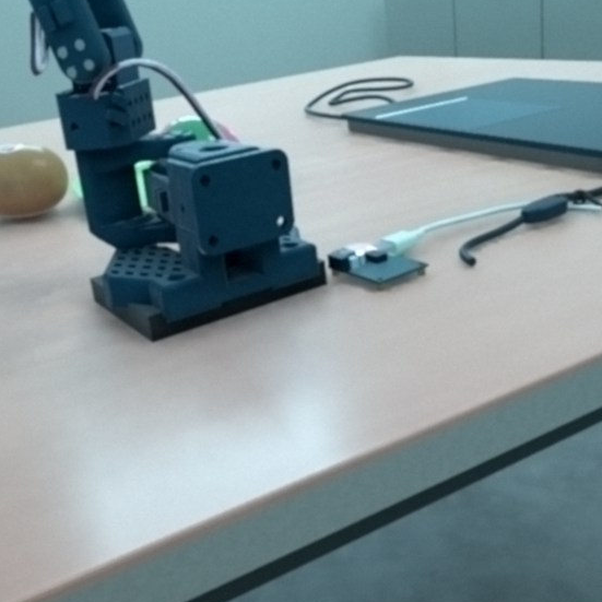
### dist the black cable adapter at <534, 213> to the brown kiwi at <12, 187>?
~37.6 cm

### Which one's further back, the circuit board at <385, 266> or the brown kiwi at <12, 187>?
The brown kiwi

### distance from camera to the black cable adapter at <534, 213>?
~48.6 cm

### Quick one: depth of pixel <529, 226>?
~49.5 cm

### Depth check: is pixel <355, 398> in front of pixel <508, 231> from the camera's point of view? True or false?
True

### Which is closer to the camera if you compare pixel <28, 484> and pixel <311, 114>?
Pixel <28, 484>

